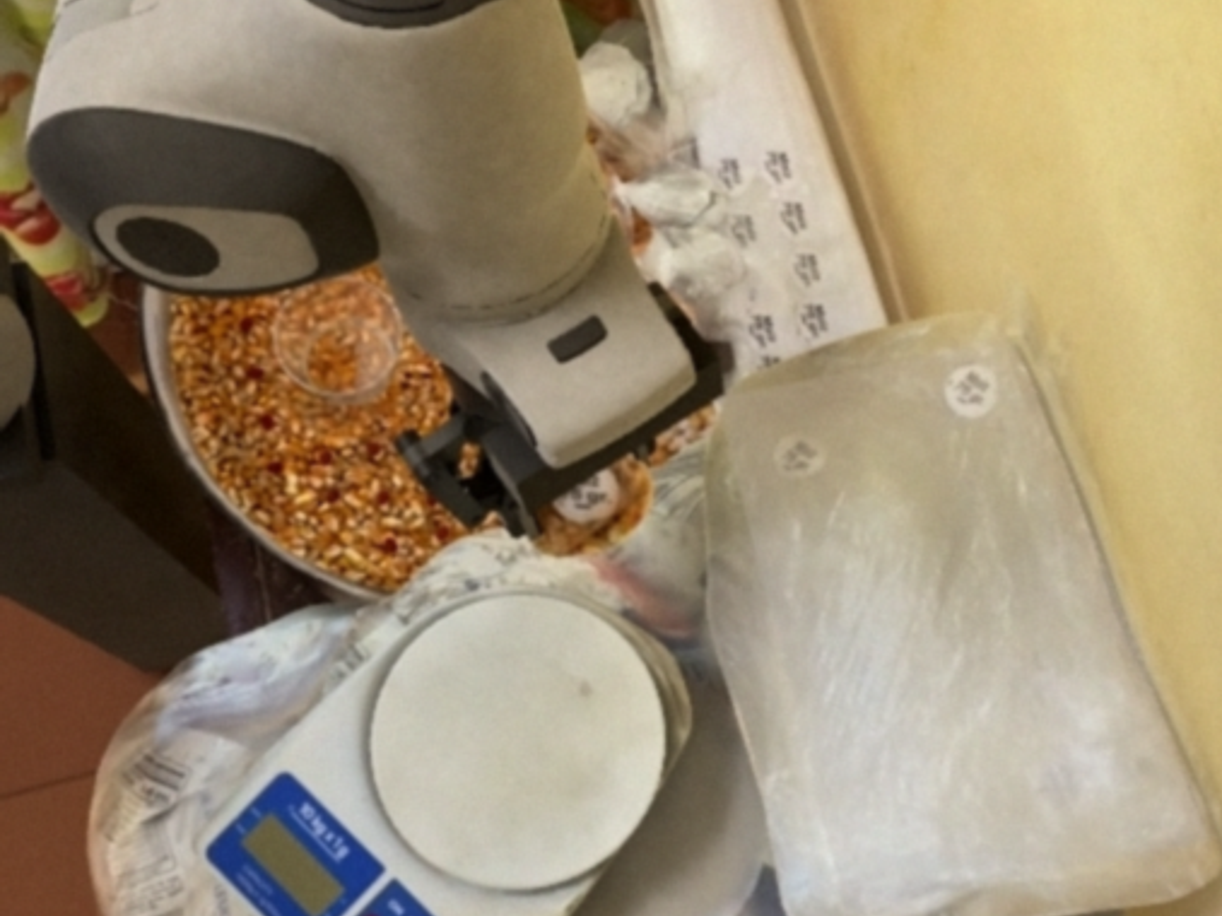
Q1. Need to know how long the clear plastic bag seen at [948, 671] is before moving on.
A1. It's about 26.6cm long.

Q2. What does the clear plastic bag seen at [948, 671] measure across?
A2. About 16.9cm.

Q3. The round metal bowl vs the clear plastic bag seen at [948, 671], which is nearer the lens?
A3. I'd say the clear plastic bag.

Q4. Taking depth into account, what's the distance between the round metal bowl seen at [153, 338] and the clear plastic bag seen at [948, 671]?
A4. They're about 52.5cm apart.

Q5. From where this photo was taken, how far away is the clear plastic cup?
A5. Estimated at 102.5cm.

